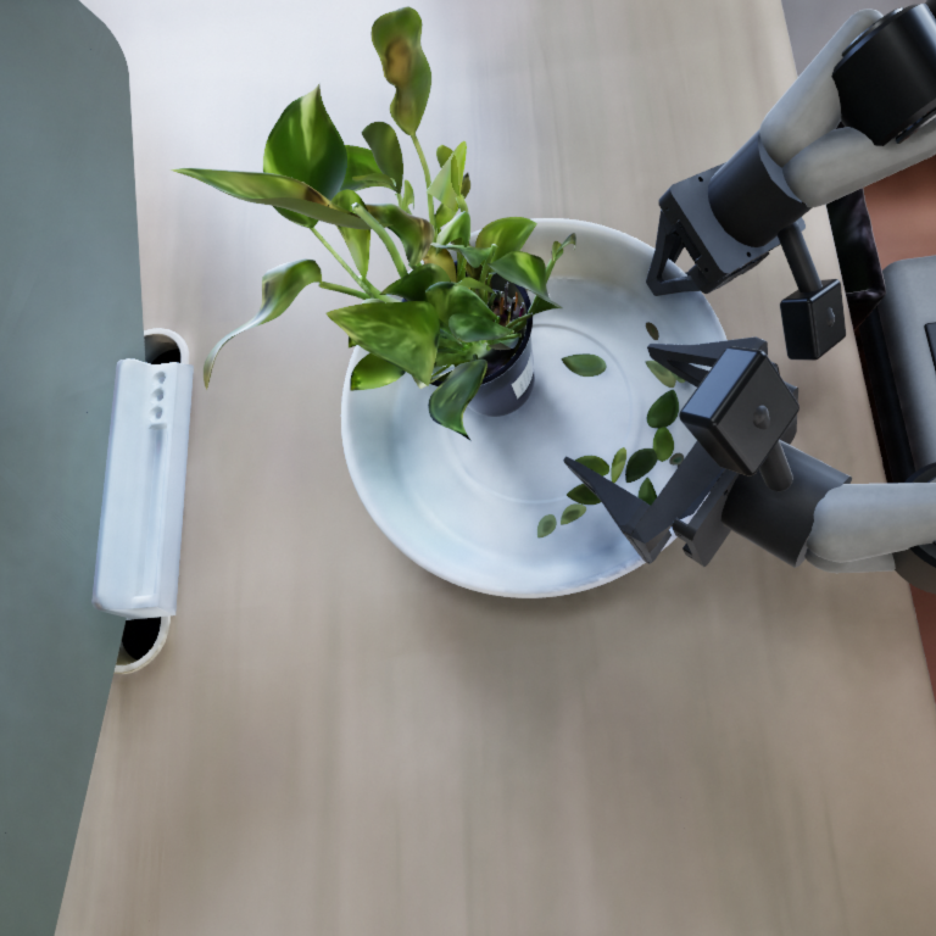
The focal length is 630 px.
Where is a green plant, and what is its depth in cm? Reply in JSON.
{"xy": [445, 326], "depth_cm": 39.8}
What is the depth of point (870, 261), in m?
0.919
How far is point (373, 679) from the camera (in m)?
0.476
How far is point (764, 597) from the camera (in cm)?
45.8
